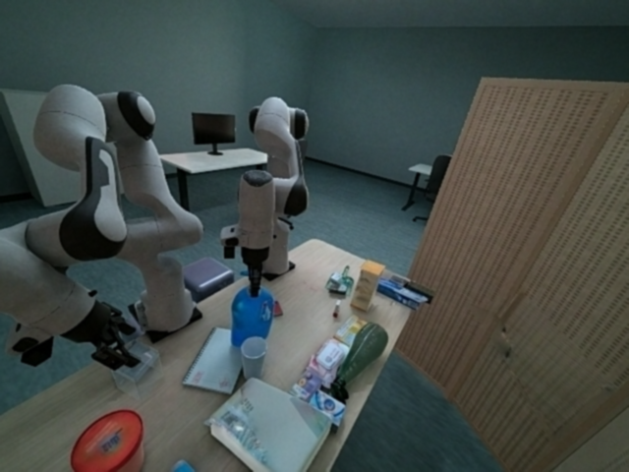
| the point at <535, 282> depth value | 1174 mm |
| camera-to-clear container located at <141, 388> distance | 677 mm |
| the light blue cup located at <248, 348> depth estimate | 788 mm |
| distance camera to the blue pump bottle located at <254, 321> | 787 mm |
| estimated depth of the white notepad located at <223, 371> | 788 mm |
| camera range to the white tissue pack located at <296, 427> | 624 mm |
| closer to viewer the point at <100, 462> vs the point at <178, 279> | The point at <100, 462> |
